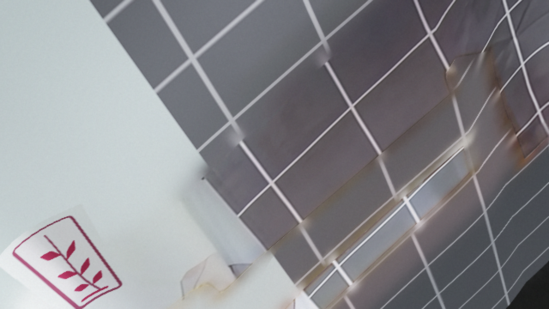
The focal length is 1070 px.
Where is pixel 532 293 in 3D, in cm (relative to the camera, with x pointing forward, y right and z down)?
(225.0, 54.1, 29.1)

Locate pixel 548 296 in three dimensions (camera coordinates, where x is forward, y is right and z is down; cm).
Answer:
(223.6, 57.2, 29.6)

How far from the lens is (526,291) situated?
2.255 metres

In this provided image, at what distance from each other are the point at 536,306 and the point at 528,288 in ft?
0.140

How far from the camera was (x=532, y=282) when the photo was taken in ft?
7.415

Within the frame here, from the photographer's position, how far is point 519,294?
7.400 ft

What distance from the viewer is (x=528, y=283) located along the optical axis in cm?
226.1

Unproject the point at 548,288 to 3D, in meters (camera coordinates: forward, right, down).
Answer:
(2.244, 0.574, 0.281)

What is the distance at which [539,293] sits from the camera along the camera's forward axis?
2245 mm

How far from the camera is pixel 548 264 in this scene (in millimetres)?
2269

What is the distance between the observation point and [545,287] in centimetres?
224.7

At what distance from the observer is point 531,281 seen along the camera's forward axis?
2.262 meters

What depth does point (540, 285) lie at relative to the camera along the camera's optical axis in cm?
225.2
